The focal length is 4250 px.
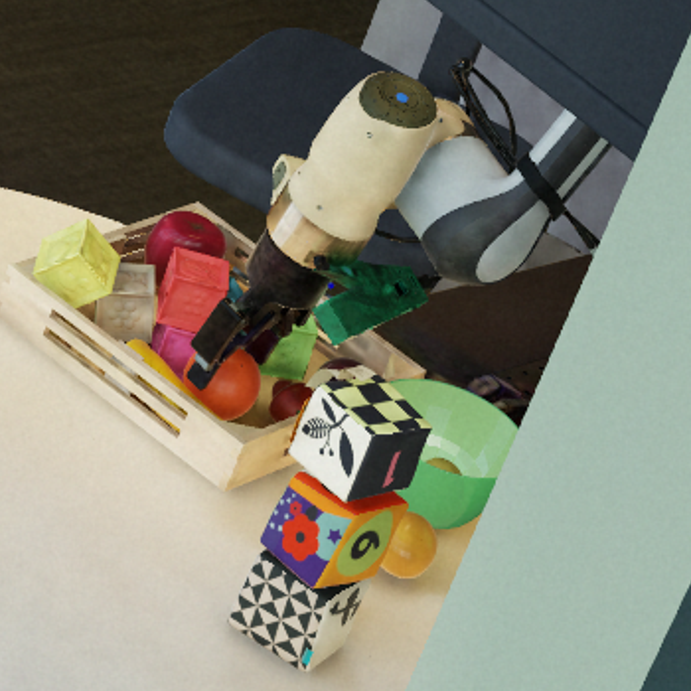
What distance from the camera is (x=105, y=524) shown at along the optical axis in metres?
3.719

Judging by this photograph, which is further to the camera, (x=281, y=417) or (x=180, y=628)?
(x=281, y=417)

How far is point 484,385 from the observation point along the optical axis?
4.105m

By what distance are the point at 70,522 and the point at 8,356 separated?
0.813ft

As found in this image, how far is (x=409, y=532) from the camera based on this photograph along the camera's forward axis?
12.374 ft

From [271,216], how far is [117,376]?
8.72 inches

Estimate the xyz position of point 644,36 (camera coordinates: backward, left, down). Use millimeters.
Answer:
(-2214, -156, -161)

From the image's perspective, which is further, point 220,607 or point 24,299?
point 24,299

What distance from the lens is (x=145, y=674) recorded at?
3.554 m

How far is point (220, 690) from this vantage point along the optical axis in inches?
140.58

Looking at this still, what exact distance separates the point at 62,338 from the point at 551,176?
20.37 inches

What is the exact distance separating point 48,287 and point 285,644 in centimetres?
48.1

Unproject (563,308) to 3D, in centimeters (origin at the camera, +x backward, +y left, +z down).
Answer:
(-438.2, -22.5, -3.8)

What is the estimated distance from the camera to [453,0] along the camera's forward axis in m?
2.292

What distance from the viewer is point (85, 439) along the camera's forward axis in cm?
382.1

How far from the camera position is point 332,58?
5588 mm
